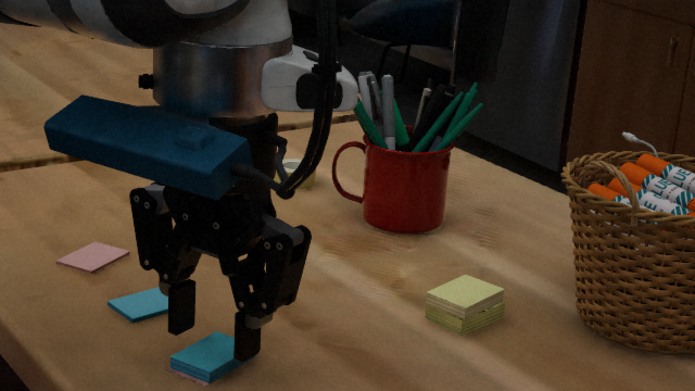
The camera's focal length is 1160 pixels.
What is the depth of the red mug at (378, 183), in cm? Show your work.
Actual size ≈ 11.1 cm
Opposite edges: (332, 179), (447, 189)
Size in the image = √((447 − 332)² + (189 − 179)²) = 115 px
Distance = focal length × actual size ÷ size in the image = 1160 × 11.1 ÷ 115 = 112.0 cm
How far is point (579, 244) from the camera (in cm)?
89.0
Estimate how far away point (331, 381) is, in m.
0.81
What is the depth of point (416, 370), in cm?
82.8
